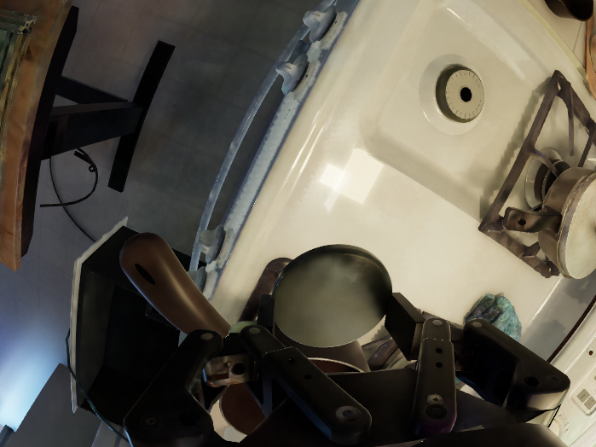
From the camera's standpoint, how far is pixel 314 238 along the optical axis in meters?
0.36

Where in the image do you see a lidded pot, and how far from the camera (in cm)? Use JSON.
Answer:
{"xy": [553, 207], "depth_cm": 31.2}

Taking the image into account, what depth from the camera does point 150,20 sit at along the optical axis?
972 mm

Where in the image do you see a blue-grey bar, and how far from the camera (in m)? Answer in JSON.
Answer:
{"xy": [288, 52], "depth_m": 0.414}

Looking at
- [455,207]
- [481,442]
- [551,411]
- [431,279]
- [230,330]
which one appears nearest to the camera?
[481,442]

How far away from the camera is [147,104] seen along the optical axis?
986 mm

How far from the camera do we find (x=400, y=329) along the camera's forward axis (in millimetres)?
145

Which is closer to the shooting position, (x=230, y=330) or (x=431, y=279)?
(x=230, y=330)

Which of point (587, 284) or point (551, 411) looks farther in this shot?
point (587, 284)

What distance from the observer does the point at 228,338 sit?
0.390 ft

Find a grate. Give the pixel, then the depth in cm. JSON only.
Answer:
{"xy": [578, 109], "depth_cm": 31.2}

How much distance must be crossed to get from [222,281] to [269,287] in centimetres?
5.7

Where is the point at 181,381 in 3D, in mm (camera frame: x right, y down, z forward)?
(-35, 48, 80)

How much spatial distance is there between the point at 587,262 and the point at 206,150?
123.2cm

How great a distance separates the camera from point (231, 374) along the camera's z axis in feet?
0.36

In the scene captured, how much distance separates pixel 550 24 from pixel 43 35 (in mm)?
799

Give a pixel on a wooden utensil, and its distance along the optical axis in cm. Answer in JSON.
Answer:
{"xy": [592, 73], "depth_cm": 28.0}

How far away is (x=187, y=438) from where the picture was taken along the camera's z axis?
0.06 meters

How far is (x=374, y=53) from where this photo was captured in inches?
11.20

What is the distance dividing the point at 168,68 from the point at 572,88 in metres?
1.26

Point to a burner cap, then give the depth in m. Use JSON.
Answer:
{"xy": [316, 281], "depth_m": 0.152}

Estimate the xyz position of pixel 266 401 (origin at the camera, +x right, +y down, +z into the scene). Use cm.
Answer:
(-1.1, 6.3, 9.7)
